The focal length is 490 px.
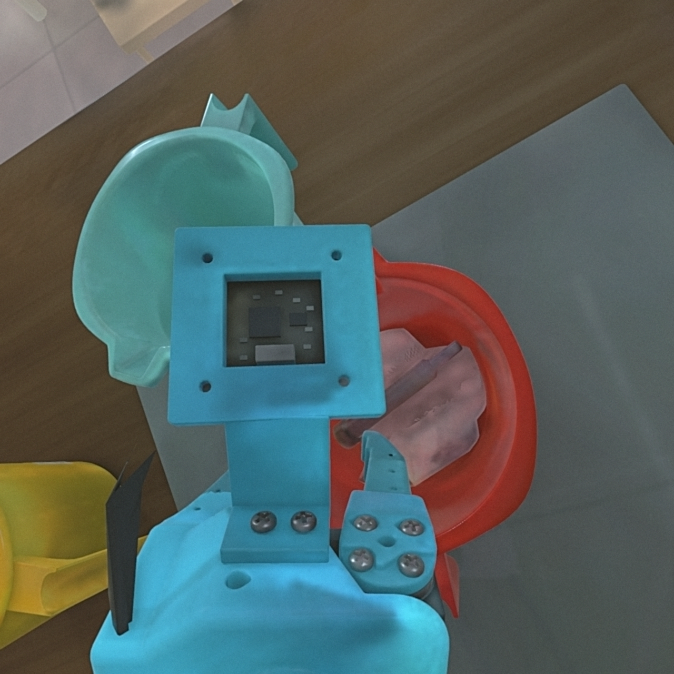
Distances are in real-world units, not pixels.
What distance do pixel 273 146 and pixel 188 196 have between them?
60 mm

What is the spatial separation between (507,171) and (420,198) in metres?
0.059

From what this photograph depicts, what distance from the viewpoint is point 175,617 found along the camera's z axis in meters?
0.087

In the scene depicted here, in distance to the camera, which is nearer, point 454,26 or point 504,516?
point 504,516

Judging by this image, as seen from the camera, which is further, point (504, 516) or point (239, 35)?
point (239, 35)

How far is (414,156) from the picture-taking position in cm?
34.2

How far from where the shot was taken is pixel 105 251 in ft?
0.894

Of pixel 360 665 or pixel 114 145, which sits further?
pixel 114 145

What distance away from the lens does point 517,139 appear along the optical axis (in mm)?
323

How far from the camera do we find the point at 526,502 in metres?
0.287

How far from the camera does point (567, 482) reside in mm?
283

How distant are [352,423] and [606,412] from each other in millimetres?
149

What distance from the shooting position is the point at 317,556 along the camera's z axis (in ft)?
0.304

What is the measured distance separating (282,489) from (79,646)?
369 mm

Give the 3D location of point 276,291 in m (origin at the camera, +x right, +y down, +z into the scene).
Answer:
(-0.014, -0.010, 0.111)

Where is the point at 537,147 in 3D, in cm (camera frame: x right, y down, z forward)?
(13.1, -12.4, 31.7)

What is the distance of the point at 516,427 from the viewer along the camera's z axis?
0.187 meters

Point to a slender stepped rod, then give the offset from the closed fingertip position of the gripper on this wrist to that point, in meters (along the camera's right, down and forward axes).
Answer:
[344,430], offset (0.006, 0.015, 0.082)
